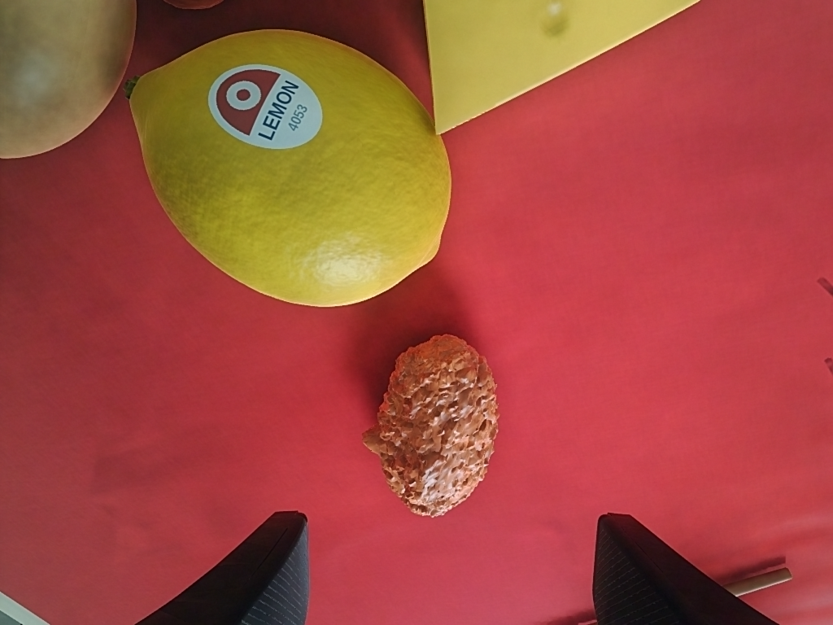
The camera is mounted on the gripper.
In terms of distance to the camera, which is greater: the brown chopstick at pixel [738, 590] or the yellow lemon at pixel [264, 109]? The brown chopstick
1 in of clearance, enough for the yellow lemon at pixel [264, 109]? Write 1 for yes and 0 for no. 0
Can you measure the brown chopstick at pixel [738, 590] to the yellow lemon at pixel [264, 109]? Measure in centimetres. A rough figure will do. 27 cm
